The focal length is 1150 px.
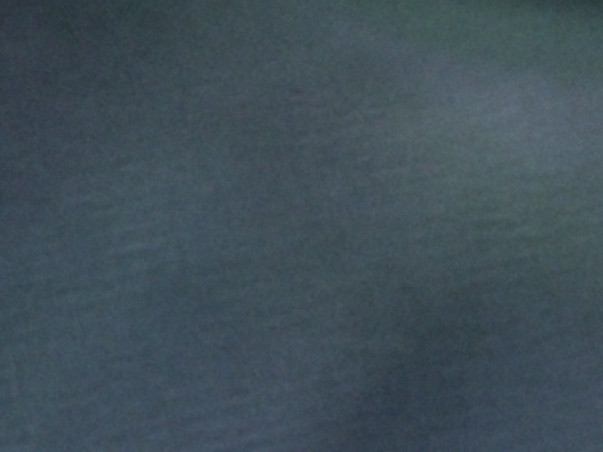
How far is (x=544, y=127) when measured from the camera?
0.534ft

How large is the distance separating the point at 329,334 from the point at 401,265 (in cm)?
1.4

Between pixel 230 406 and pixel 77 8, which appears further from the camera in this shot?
pixel 77 8

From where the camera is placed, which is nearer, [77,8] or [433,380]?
[433,380]

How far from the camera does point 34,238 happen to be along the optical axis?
15.5 centimetres

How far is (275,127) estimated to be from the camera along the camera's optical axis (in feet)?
0.534

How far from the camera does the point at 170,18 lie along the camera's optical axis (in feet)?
0.561

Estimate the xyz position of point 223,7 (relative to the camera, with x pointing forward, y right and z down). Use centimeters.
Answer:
(17.2, -1.2, -3.3)

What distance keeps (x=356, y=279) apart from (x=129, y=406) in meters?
0.034

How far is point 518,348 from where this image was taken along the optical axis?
5.84 inches

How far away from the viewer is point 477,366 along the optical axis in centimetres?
14.7

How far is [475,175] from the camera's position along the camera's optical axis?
0.523 ft

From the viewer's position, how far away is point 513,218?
15.6 cm

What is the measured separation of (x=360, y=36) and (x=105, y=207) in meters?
0.045

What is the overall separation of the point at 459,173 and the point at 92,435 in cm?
6.0

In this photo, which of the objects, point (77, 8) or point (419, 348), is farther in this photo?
point (77, 8)

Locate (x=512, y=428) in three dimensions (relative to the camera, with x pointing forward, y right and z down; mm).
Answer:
(144, 26, 25)

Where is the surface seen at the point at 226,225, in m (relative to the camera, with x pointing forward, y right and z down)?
(0.156, -0.010, 0.000)

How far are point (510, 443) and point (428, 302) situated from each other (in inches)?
0.82

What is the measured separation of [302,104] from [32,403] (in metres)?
0.055

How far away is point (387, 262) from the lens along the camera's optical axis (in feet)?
0.504
